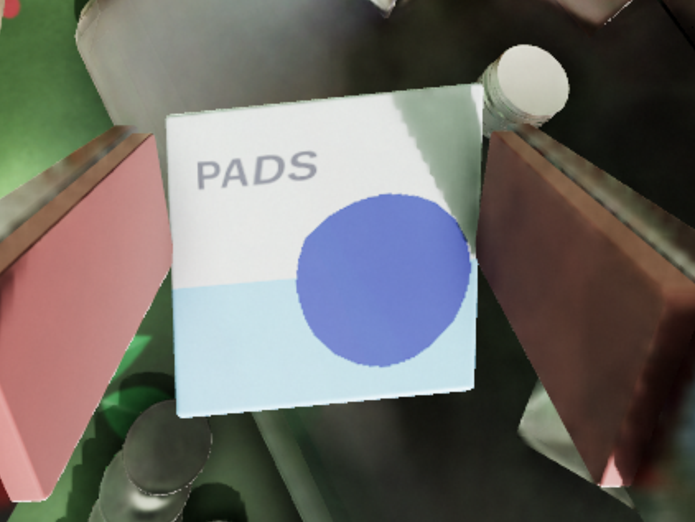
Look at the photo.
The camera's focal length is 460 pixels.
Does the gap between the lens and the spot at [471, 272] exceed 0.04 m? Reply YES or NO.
YES

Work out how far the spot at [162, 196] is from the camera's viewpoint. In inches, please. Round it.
3

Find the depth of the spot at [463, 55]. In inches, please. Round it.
6

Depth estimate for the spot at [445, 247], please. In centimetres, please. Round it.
8

